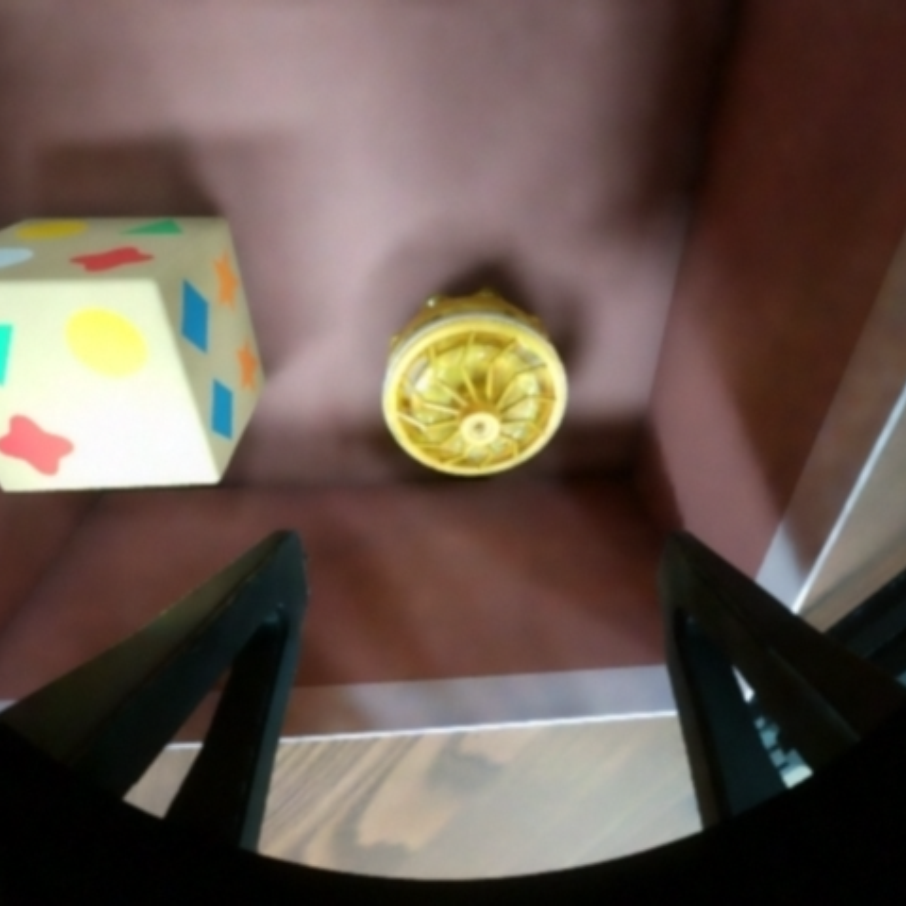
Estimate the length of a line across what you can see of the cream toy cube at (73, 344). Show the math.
True size ≈ 6.5 cm
Edges: (68, 219), (79, 488)
Apparent size = √((79 − 68)² + (488 − 219)²) = 269 px
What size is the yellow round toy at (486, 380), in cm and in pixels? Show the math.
True size ≈ 4.9 cm
Edges: (385, 380), (565, 380)
Apparent size = 565 − 385 = 180 px
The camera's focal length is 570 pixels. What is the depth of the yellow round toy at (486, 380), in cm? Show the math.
Distance from the camera = focal length × true size / apparent size = 570 × 4.9 / 180 = 15.5 cm
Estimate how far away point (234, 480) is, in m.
0.197
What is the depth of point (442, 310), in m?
0.152
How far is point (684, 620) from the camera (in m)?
0.097
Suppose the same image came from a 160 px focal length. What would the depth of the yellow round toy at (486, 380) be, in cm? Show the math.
Distance from the camera = focal length × true size / apparent size = 160 × 4.9 / 180 = 4.4 cm
